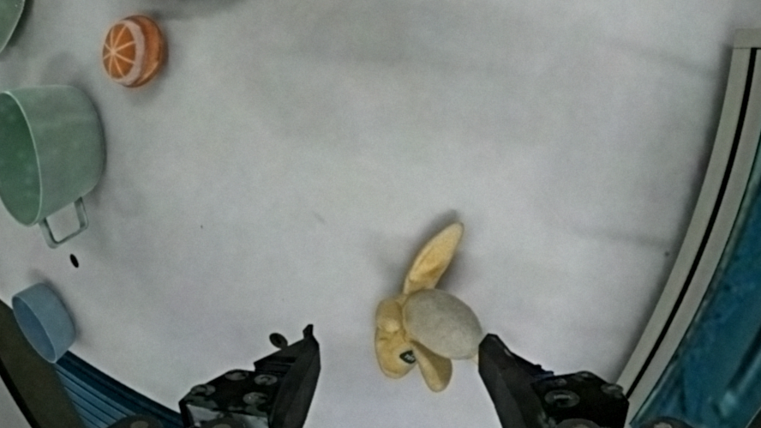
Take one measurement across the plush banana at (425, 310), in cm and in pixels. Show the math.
Physical size ≈ 5.9 cm
Endpoints: (375, 320), (466, 303)
Size in the image = √((466 − 375)² + (320 − 303)²) = 93 px
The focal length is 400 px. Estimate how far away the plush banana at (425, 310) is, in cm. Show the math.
Depth = focal length × physical size / size in the image = 400 × 5.9 / 93 = 25.4 cm
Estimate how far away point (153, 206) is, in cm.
31.7
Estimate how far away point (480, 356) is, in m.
0.141
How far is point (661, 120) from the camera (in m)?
0.230
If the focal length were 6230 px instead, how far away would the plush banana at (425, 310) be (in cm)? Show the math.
Depth = focal length × physical size / size in the image = 6230 × 5.9 / 93 = 395.2 cm
